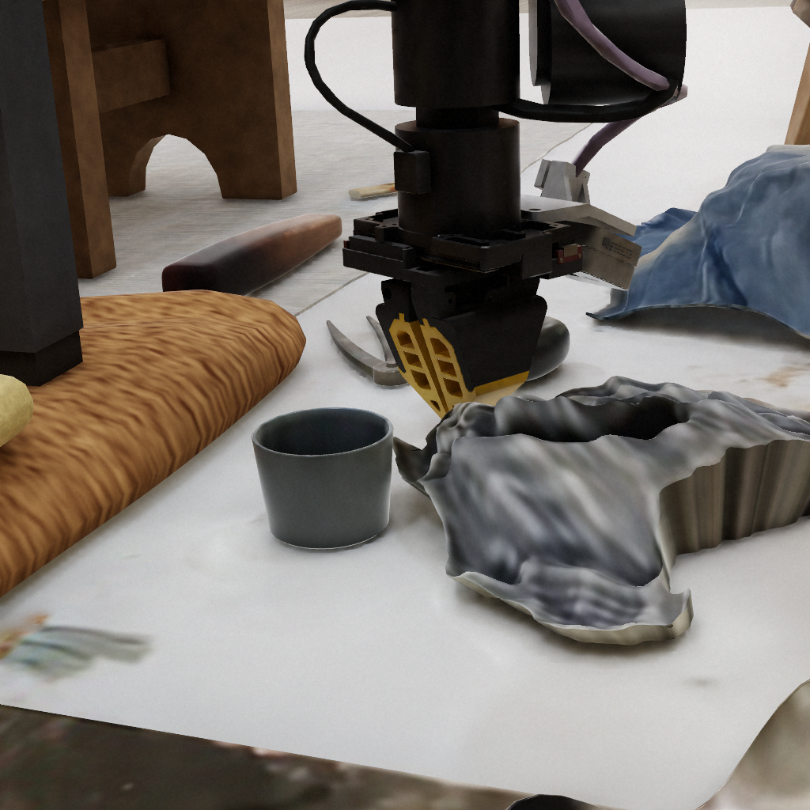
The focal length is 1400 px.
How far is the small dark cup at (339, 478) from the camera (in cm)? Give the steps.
Real size ≈ 5.5 cm
Endpoints: (259, 478), (391, 478)
Apparent size = 391 − 259 = 132 px
Depth = focal length × real size ÷ apparent size = 1400 × 5.5 ÷ 132 = 58.3 cm
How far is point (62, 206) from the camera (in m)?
0.65
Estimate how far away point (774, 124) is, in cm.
160.6
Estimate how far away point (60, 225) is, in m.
0.65
